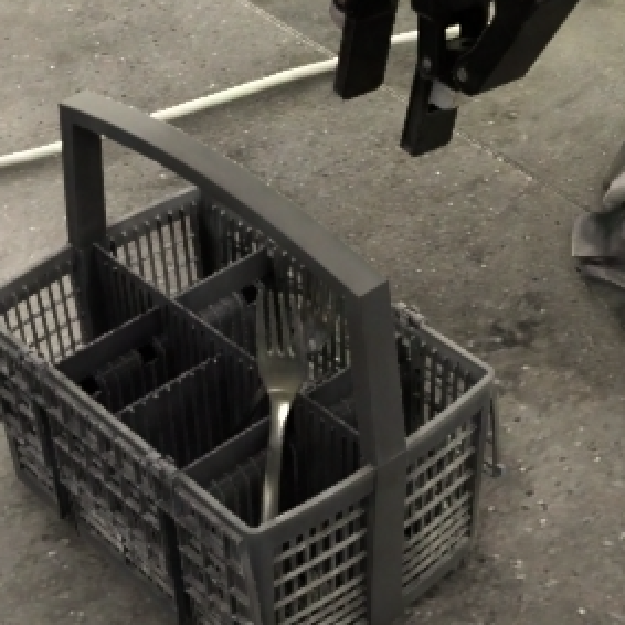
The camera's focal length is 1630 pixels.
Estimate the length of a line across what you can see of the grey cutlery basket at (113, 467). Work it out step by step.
Actual span: about 25.5 cm
Opposite edges: (50, 253), (434, 583)
Span in the image = sqrt((434 - 50)^2 + (583 - 253)^2) = 506 px
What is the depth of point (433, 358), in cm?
76.5
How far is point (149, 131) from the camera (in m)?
0.73
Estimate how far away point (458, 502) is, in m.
0.78
